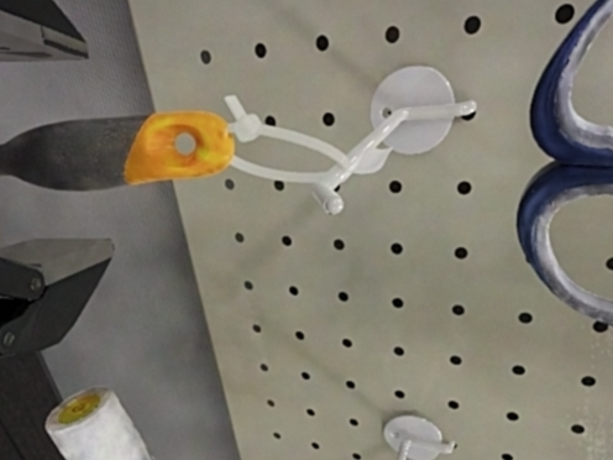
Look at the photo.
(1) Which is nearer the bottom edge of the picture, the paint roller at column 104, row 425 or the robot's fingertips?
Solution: the paint roller at column 104, row 425
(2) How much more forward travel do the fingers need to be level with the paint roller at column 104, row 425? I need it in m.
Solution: 0.056 m
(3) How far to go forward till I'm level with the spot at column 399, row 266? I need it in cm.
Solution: 5.8 cm
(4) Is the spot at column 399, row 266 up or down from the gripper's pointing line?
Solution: down
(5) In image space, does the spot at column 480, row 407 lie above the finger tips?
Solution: no
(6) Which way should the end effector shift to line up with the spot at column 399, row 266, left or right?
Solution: right
